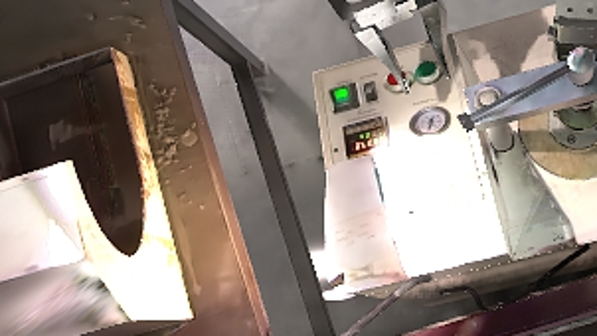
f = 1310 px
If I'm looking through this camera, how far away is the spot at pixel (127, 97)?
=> It's roughly 1.68 m from the lens.
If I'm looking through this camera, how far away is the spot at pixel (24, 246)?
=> Estimated at 1.38 m.
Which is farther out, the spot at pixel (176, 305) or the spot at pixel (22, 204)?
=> It would be the spot at pixel (176, 305).
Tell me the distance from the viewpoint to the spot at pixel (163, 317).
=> It's 1.56 m away.
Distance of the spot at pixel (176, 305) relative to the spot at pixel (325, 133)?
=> Approximately 0.29 m.
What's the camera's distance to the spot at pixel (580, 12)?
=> Maybe 1.38 m.
